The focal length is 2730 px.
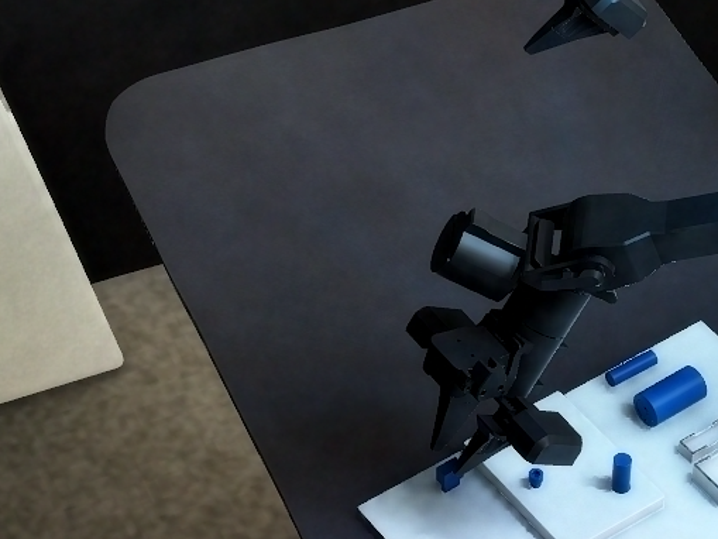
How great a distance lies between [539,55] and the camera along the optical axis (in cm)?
278.9

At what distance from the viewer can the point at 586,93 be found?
274.8 centimetres

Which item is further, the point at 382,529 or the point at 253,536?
the point at 253,536

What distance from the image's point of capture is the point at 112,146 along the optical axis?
270.6 cm

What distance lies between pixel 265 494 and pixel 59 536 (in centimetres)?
27.1

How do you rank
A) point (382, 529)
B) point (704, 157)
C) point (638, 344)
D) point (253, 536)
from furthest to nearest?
1. point (253, 536)
2. point (704, 157)
3. point (638, 344)
4. point (382, 529)

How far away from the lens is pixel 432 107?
2737 millimetres

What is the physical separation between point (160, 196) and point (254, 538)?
0.92m

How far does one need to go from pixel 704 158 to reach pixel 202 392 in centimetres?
114.4

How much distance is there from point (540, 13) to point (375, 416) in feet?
1.90

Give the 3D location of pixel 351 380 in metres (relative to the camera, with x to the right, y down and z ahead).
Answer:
(-0.006, 0.101, 2.483)

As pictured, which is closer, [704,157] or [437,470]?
[437,470]

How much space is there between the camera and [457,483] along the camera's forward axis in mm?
2383

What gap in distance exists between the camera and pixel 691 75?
276.4 centimetres

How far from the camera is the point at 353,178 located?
2668mm

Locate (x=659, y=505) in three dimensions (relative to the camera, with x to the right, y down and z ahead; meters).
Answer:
(0.258, 0.203, 2.360)

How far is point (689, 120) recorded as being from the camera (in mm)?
2718
